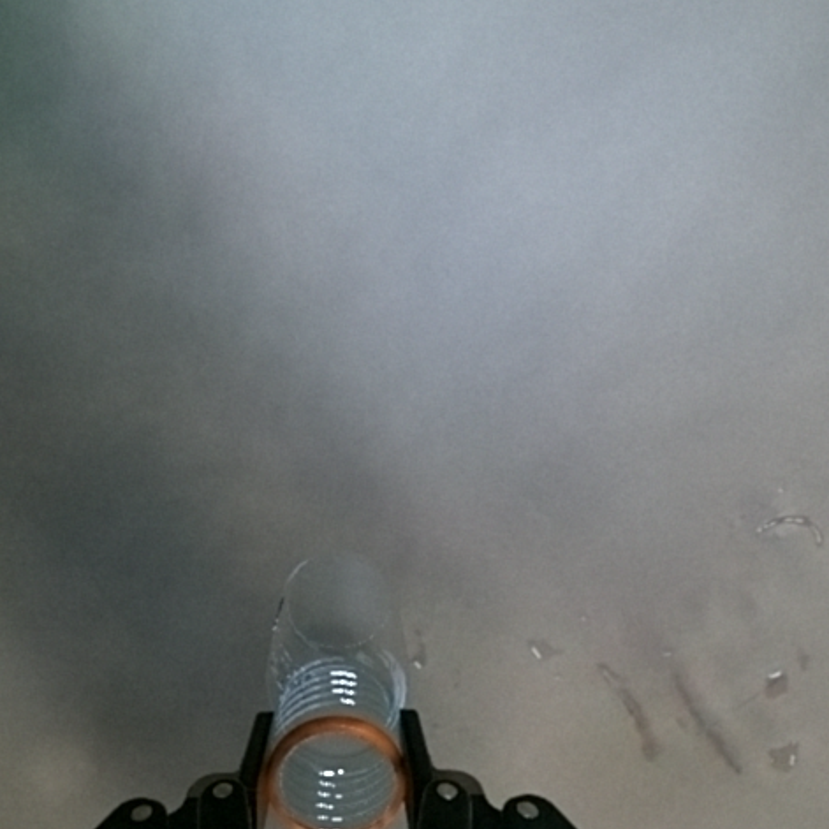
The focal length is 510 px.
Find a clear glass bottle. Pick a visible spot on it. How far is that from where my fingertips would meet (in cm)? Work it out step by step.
Where the fingertips would meet: pixel (337, 733), depth ≈ 17.5 cm
Clear glass bottle: pixel (317, 659), depth ≈ 18.1 cm
Forward = object depth − fingertip depth = 18.1 − 17.5 = 0.6 cm
Right of the fingertips ≈ -0.7 cm
Down from the fingertips ≈ -2.3 cm
Total distance = √(forward² + right² + down²) = √(0.6² + (-0.7)² + (-2.3)²) = 2.5 cm
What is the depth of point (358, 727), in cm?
15.0
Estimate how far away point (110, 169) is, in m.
0.271
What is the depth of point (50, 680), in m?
0.321
